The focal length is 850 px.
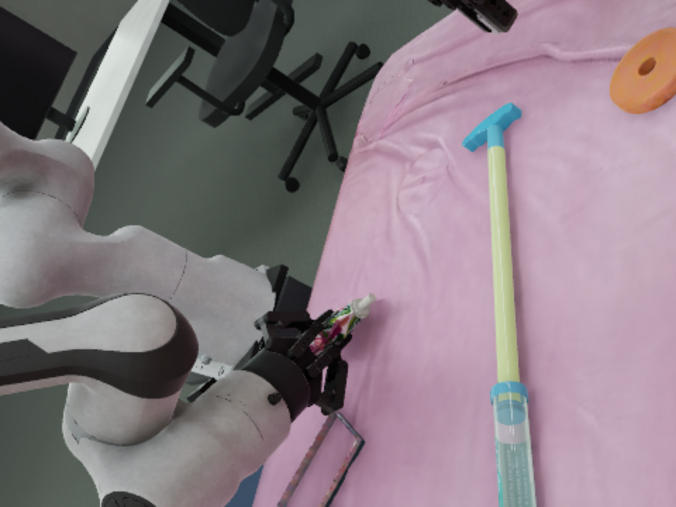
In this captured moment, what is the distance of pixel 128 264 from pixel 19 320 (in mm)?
433

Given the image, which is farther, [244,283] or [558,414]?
[244,283]

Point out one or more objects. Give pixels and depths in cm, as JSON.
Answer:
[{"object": "orange round disc", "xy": [672, 51], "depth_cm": 76.9}]

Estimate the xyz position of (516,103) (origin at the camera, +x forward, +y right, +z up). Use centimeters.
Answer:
(96.2, 20.0, 16.9)

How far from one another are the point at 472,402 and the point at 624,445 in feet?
0.59

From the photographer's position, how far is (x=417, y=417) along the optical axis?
845mm

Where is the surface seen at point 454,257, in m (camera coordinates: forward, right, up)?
(0.922, 0.125, -0.004)

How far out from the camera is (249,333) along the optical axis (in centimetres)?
120.1

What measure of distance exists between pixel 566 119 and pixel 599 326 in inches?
10.16

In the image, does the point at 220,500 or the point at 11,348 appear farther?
the point at 220,500

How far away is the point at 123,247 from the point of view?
1.12 metres

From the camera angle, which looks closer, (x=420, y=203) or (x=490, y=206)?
(x=490, y=206)

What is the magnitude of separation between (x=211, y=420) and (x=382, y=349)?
9.92 inches

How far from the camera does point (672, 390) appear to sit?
0.62 metres

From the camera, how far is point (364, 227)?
112.0 cm

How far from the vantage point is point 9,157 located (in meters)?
1.02

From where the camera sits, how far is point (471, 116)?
3.378 ft

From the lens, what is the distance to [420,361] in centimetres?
88.5
